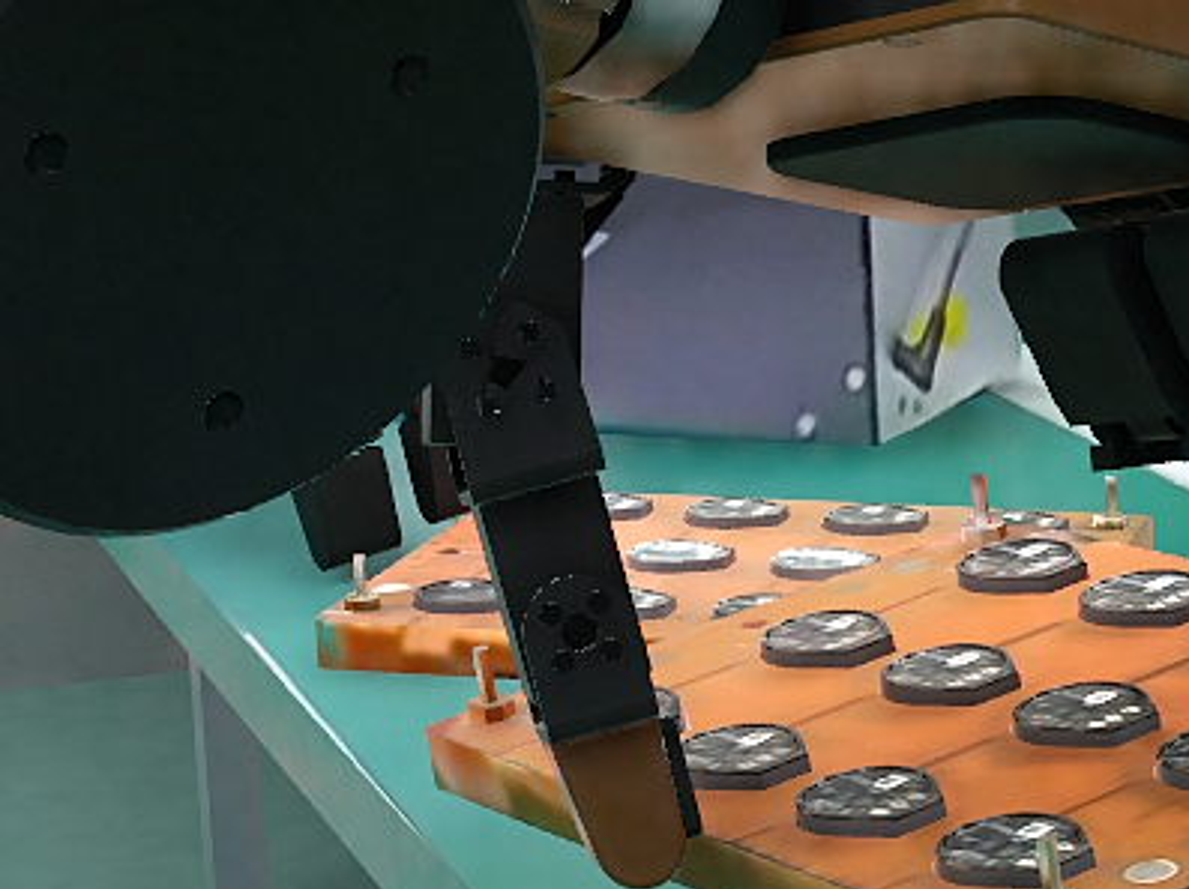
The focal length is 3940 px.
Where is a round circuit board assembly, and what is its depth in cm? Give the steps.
Position in the image: (977, 567)
Edge pixels: (956, 567), (1087, 567)
Apparent size = 1087 - 956 = 131 px
Actual size ≈ 2.8 cm
Distance from the camera = focal length · actual size / apparent size = 3940 · 2.8 / 131 = 84.2 cm
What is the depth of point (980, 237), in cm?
131.7
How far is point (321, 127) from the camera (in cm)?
39.6
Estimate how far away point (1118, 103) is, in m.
0.607
